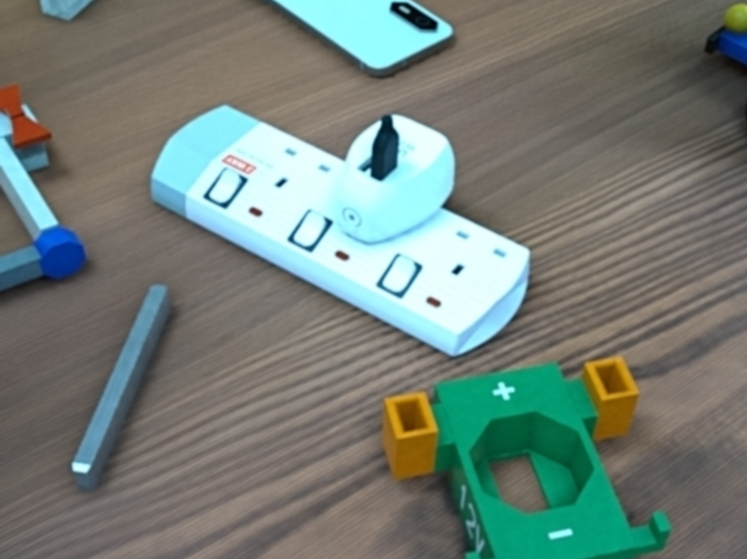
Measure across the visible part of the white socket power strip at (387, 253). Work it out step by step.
Real span ~ 20.9 cm
Opposite edges: (164, 147), (513, 314)
Span in pixels = sqrt((513 - 164)**2 + (314 - 147)**2) = 387 px
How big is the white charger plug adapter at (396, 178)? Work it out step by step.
Real span ~ 6.8 cm
Opposite edges: (368, 241), (421, 125)
Span in pixels = sqrt((421 - 368)**2 + (241 - 125)**2) = 128 px
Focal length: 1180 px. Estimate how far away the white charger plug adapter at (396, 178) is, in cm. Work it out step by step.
Distance from the camera = focal length * real span / span in pixels = 1180 * 6.8 / 128 = 62.7 cm
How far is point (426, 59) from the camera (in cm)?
74.7
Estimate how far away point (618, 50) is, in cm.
77.4
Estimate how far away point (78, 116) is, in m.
0.679
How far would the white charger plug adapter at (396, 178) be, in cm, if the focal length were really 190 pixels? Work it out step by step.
Distance from the camera = focal length * real span / span in pixels = 190 * 6.8 / 128 = 10.1 cm
